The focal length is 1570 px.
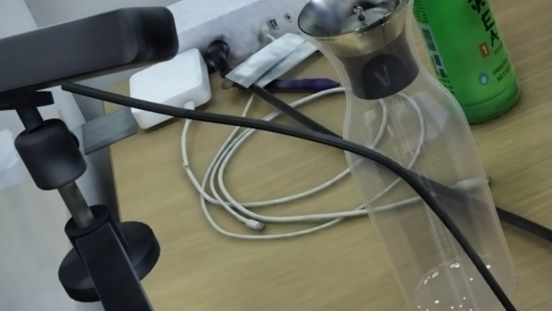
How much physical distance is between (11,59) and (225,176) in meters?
0.695

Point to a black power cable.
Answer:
[521, 223]

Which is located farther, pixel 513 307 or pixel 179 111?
pixel 513 307

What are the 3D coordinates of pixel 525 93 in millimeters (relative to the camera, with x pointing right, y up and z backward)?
(219, 54, -1377)

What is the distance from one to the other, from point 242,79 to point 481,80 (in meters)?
0.289

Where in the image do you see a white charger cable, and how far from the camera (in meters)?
[279,201], 1.374 meters

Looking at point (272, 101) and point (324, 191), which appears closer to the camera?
point (324, 191)

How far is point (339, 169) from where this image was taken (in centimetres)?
138.8

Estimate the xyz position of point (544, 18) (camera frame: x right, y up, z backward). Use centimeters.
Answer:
(25.3, 12.9, -147.8)

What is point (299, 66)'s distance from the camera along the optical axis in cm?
158.4

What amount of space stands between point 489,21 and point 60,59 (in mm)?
643

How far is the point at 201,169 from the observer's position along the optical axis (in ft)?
4.862

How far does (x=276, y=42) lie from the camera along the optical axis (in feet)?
5.207

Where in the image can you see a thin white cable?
(208, 217)

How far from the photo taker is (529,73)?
140.4cm

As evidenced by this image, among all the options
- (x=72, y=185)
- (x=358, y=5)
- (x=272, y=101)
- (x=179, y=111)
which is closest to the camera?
(x=179, y=111)

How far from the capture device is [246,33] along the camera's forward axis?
162.8cm

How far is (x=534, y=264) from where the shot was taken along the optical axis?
46.03 inches

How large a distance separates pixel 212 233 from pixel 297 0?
1.111 feet

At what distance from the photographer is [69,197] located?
0.805 meters
